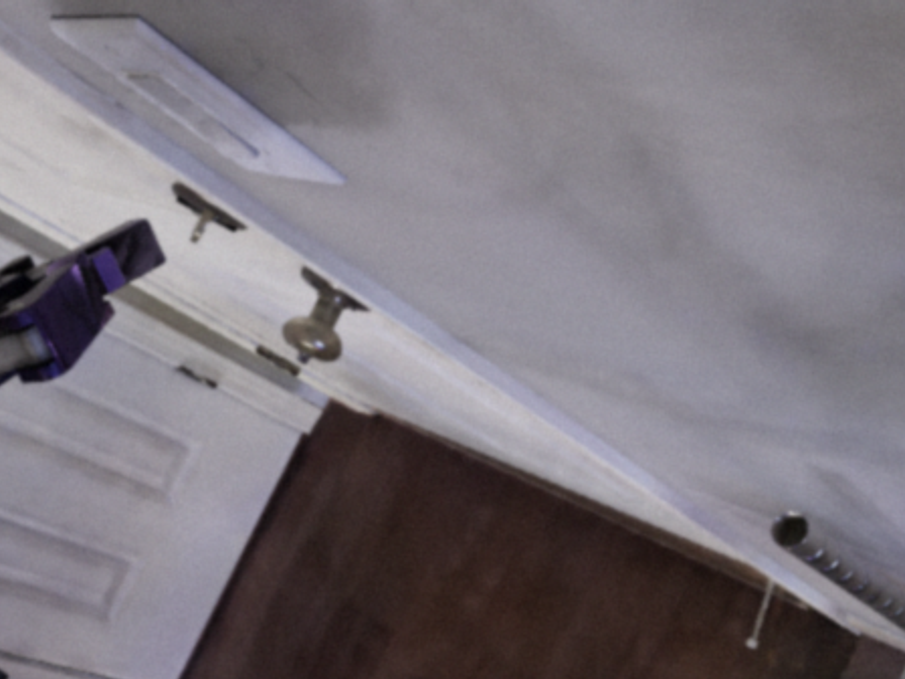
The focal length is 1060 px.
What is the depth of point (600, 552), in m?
1.685
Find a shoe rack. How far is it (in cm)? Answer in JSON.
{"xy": [859, 572], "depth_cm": 64.3}
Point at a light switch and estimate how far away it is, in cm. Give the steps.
Pixel: (192, 79)
Opposite edges: (85, 16), (315, 181)
Apparent span = sqrt((315 - 85)**2 + (181 - 16)**2) = 283 px
True span ~ 12.3 cm
Depth = focal length * true span / apparent span = 1060 * 12.3 / 283 = 46.1 cm
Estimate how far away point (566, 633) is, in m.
1.673
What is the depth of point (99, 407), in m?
1.938
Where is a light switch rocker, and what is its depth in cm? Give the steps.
Pixel: (209, 128)
Opposite edges: (137, 75), (246, 157)
Apparent span = sqrt((246 - 137)**2 + (157 - 75)**2) = 136 px
True span ~ 6.2 cm
Depth = focal length * true span / apparent span = 1060 * 6.2 / 136 = 48.3 cm
